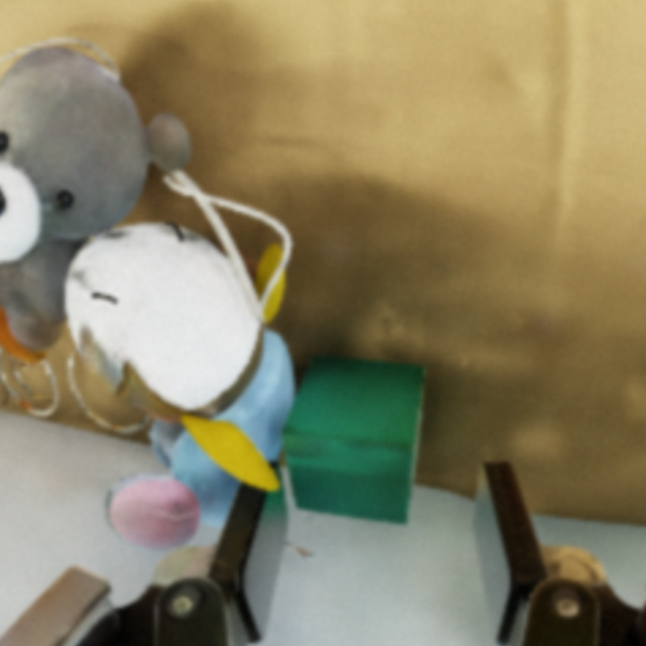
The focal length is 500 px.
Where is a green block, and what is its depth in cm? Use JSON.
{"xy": [335, 465], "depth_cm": 11.1}
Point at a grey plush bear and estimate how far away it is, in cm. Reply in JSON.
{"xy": [20, 223], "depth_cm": 6.7}
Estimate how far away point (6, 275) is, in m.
0.08
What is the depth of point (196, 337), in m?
0.08
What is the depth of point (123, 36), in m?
0.08
